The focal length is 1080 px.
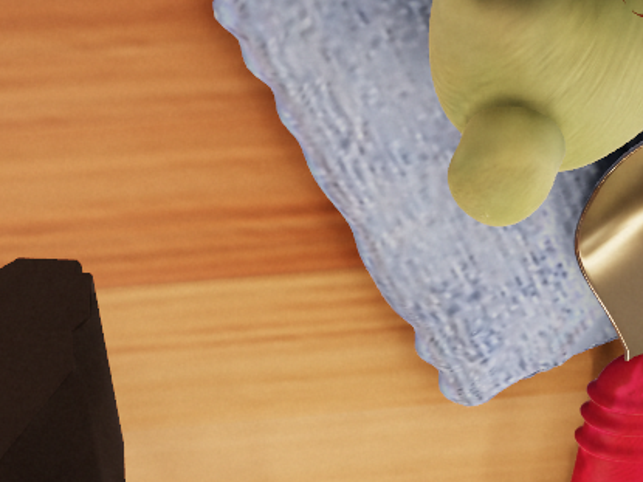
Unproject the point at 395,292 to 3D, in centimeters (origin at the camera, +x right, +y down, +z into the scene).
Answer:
(1.2, 0.8, 17.1)

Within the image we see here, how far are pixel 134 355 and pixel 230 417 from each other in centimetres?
2.1

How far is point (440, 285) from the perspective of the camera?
0.170 metres

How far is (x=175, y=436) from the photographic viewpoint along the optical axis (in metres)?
0.199

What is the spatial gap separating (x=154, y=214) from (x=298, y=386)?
0.042 m

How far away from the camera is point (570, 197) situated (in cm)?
16.6

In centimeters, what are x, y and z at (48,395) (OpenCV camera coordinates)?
(-1.8, 1.0, 7.4)

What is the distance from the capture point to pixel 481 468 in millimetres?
205

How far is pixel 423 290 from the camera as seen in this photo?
0.559ft

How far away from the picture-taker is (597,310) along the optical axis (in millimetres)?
177

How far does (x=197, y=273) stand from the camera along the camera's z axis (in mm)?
180

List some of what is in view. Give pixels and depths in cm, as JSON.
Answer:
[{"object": "spoon", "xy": [628, 464], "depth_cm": 18.2}]

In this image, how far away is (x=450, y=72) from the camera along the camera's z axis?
11.7cm

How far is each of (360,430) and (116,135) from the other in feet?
0.234
